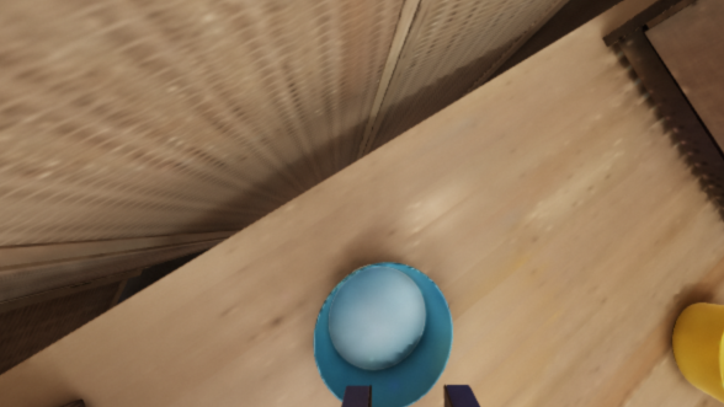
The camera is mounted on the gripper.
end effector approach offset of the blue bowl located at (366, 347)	0.131 m.
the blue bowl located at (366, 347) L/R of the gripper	Left.
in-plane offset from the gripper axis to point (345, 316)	0.048 m left; 0.013 m down.
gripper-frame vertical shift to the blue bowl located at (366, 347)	0.043 m down.
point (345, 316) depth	0.246 m.
